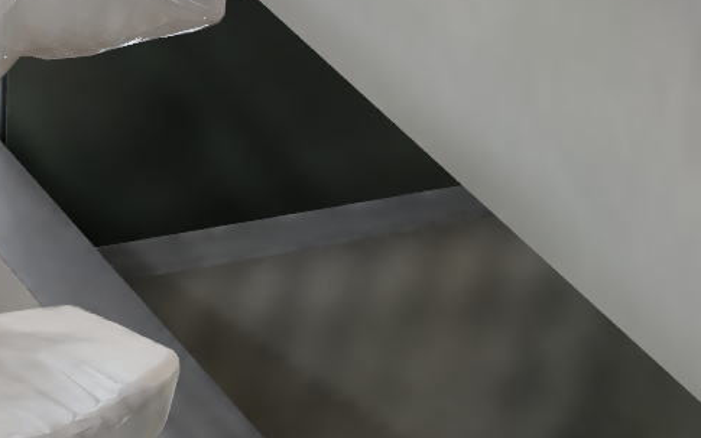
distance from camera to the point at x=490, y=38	54.1 centimeters
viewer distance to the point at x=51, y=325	49.6 centimeters
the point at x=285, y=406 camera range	82.2 centimeters
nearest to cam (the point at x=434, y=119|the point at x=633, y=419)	The point at x=434, y=119
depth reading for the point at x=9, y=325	49.5 centimeters
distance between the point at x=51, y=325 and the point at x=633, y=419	38.7 centimeters
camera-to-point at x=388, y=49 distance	57.3 centimeters
